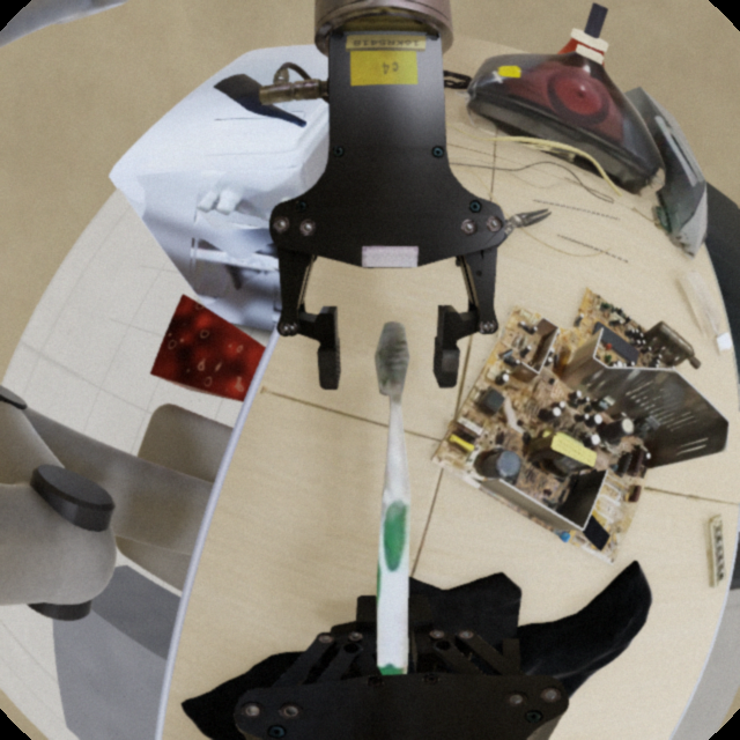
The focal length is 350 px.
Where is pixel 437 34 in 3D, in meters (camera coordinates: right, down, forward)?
(0.026, -0.127, 0.085)

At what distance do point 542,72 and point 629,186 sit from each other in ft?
0.745

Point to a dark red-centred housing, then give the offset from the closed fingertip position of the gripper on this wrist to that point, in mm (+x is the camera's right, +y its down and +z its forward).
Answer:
[574, 94], offset (291, -507, 208)

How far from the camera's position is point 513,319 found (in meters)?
0.311

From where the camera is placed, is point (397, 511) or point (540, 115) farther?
point (540, 115)

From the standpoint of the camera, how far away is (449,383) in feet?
0.486

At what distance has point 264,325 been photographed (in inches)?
46.64

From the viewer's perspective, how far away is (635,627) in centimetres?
17.4

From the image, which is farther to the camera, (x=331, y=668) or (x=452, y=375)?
(x=452, y=375)

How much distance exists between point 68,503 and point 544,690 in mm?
371

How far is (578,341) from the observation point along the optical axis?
302mm

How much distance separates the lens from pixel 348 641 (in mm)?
95

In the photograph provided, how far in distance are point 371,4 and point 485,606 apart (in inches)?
13.89

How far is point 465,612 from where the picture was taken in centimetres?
21.5

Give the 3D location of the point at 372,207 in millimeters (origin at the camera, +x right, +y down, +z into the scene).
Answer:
(1, -59, 116)

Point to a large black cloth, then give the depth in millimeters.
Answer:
[567, 642], 188 millimeters

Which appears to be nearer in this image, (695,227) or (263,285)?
(695,227)

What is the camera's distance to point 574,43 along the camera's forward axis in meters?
0.320

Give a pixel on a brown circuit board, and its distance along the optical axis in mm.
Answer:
(537, 456), 250 mm

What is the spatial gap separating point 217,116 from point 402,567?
904 millimetres
